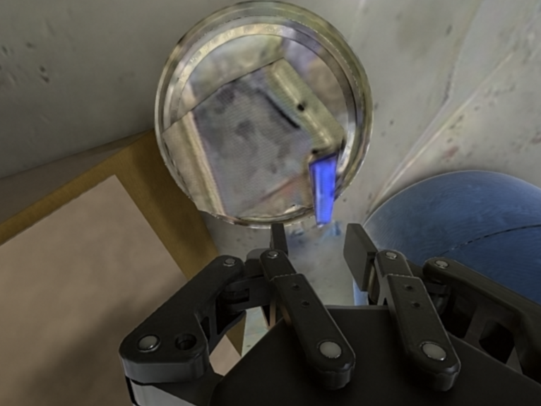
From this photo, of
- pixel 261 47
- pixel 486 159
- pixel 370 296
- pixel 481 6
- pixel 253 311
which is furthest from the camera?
pixel 253 311

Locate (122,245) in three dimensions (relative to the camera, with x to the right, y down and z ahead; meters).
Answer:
(-0.083, 0.024, 0.157)

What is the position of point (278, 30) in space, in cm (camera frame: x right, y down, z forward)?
(0.4, -10.4, 19.0)

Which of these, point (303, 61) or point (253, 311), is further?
point (253, 311)

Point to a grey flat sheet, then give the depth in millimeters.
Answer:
[253,138], 210 millimeters

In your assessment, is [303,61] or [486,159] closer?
[303,61]

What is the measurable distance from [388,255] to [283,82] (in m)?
0.129

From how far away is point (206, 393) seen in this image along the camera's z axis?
0.070m

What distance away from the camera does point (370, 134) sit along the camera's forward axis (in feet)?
0.703

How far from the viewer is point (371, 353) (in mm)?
76

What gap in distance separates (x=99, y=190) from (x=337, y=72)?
0.161 meters

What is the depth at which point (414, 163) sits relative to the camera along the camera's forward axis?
0.312 meters

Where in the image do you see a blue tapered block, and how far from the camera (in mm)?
(322, 190), 219 mm

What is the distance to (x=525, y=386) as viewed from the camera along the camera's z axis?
0.223 feet

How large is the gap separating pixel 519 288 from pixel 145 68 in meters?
0.327

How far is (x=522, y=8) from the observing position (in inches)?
10.09

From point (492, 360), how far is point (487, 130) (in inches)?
11.36

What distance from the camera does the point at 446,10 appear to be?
257 millimetres

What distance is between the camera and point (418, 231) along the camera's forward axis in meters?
0.251
